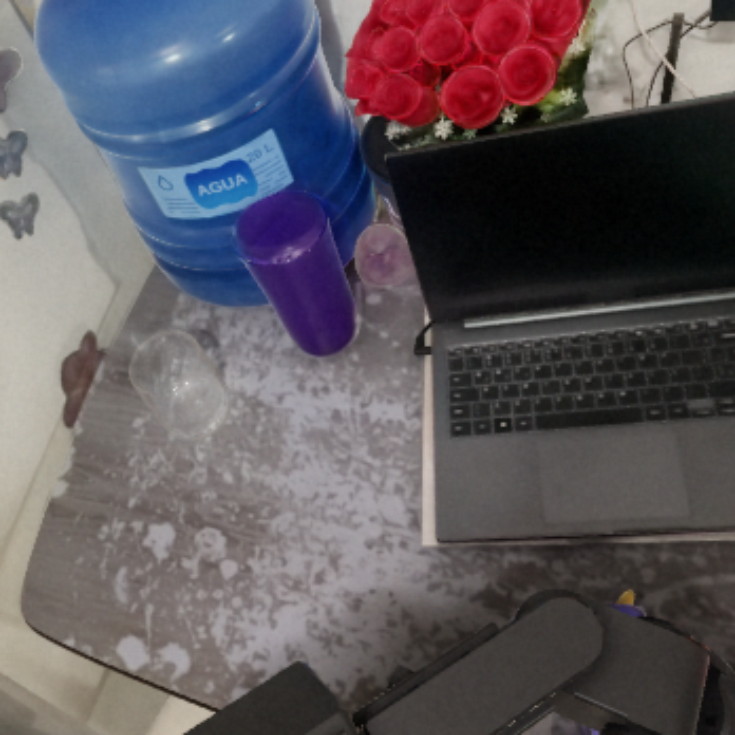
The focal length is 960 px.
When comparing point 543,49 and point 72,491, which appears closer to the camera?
point 543,49

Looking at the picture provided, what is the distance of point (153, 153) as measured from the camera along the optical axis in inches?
34.81

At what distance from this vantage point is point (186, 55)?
2.641 feet

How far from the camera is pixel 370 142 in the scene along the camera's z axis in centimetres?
104.6

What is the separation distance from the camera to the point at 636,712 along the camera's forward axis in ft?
1.890

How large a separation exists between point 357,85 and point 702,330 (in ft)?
1.291

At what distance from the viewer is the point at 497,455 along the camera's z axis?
918mm

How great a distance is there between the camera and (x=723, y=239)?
35.83 inches

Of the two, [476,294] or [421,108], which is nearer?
[421,108]

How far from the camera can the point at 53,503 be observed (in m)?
1.025

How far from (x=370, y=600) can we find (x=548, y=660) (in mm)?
329

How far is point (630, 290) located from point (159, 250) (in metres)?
0.491

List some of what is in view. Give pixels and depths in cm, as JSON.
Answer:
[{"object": "purple cup", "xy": [286, 220], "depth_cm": 98.0}, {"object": "big blue water jug", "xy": [163, 81], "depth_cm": 81.5}, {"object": "grey laptop", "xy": [643, 425], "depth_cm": 90.2}]

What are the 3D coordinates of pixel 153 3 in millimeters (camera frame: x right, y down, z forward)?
(-188, -321, 806)

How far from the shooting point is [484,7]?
78.2cm

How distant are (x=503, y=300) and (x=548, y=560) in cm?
26.1

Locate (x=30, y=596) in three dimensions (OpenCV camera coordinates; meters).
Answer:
(-0.346, 0.233, 0.967)

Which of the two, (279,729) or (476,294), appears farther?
(476,294)
